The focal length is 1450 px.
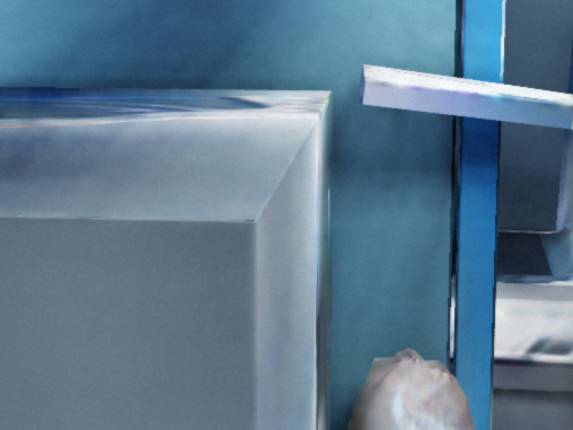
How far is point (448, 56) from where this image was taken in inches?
35.93

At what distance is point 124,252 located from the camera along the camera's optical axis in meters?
0.52

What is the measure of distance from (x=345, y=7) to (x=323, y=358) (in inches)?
8.67

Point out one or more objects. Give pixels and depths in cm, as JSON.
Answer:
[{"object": "pale rectangular bar", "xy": [499, 104], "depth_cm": 82.4}]

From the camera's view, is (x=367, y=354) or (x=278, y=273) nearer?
(x=278, y=273)

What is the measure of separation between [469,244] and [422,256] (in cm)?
3.4

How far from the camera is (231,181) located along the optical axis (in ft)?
1.94

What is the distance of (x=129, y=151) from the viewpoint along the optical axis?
66.7 centimetres

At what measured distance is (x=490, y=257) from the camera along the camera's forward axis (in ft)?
3.03

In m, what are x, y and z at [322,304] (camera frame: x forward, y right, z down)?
(0.851, 0.021, 0.052)

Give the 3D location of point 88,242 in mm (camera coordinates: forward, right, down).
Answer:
(521, -71, 10)

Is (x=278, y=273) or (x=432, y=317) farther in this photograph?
(x=432, y=317)

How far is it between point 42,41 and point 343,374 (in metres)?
0.29

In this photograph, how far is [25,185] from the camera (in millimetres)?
581

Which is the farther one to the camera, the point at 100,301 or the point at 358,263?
the point at 358,263

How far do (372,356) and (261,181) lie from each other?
1.258 ft

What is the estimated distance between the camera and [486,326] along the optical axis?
93.1cm

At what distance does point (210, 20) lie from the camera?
91.7cm
